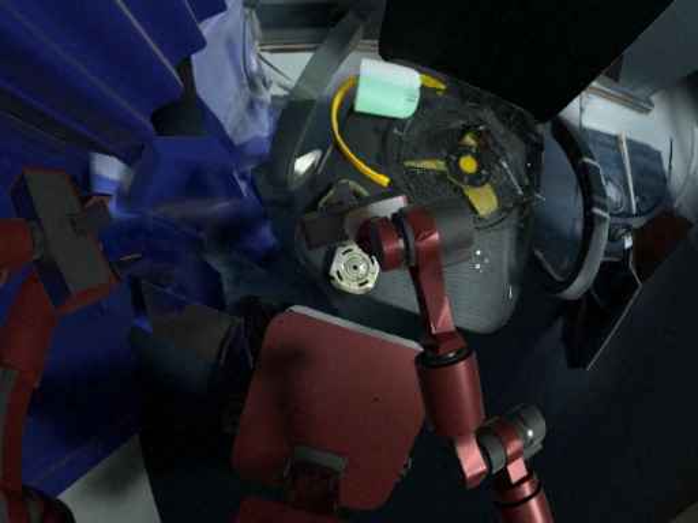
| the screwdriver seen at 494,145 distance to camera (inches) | 25 |
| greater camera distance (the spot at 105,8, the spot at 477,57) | spot at 477,57 |
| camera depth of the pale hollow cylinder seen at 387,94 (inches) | 23 |
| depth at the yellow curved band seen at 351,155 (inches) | 26 |
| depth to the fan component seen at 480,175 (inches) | 26 |
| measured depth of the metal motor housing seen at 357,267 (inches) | 25 |
